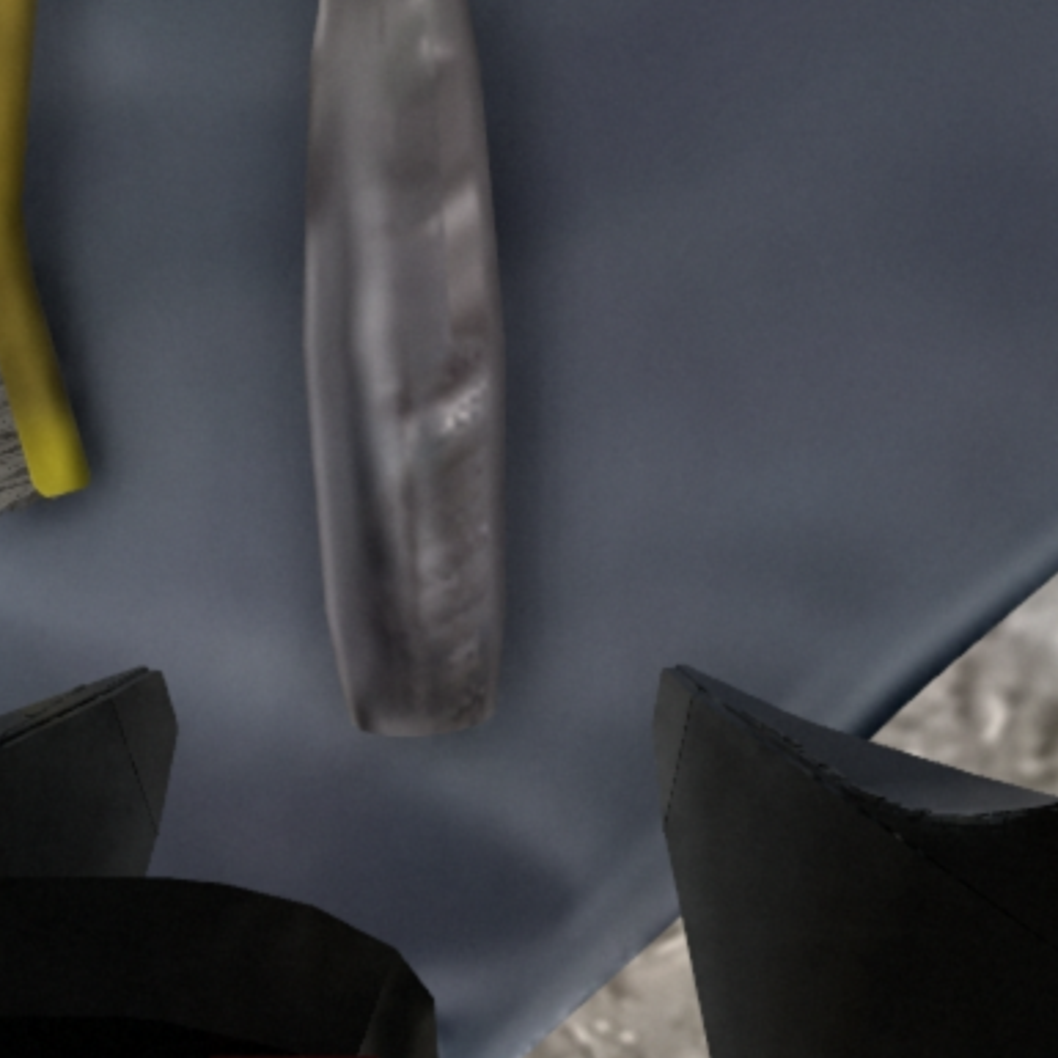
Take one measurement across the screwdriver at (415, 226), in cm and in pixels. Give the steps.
Physical span ≈ 2.6 cm
Edges: (305, 226), (494, 226)
Span in the image = 494 - 305 = 189 px
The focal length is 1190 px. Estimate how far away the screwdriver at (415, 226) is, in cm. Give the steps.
Distance = focal length · physical span / span in the image = 1190 · 2.6 / 189 = 16.4 cm
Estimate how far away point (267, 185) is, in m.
0.202
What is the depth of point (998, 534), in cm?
15.1
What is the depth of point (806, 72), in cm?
16.3
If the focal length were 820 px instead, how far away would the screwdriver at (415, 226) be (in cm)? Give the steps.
Distance = focal length · physical span / span in the image = 820 · 2.6 / 189 = 11.3 cm
